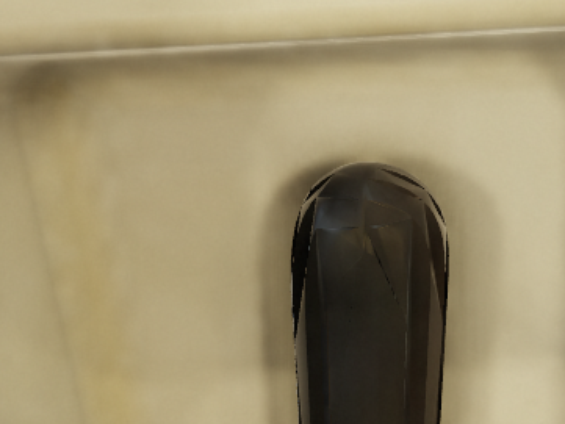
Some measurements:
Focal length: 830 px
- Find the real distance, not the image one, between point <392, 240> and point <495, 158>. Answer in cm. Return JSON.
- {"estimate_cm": 1.9}
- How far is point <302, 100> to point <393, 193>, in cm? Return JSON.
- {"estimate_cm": 1.7}
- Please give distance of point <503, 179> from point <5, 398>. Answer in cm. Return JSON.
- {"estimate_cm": 5.8}
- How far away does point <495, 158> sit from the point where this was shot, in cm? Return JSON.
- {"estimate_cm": 9.2}
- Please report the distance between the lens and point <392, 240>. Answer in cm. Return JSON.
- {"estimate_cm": 8.1}
